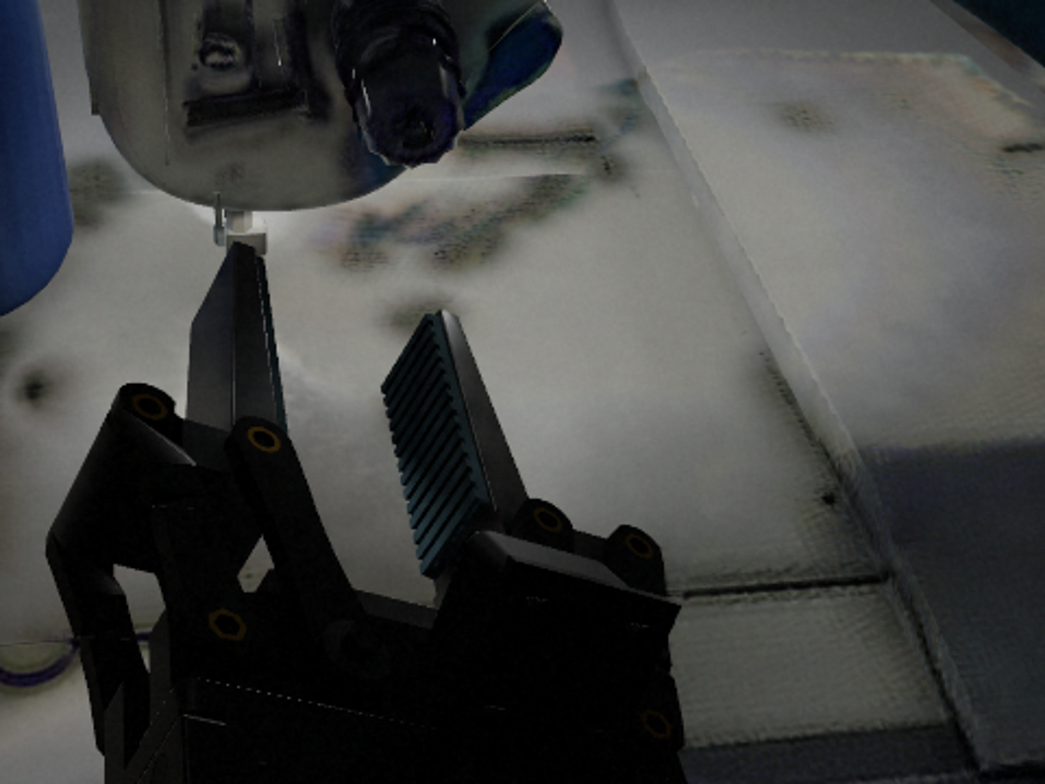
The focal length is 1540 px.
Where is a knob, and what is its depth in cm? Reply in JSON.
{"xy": [425, 94], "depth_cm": 29.6}
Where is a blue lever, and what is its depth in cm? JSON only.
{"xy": [514, 64], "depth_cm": 33.7}
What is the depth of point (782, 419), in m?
0.43
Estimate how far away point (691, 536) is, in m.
0.39
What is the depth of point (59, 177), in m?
0.45
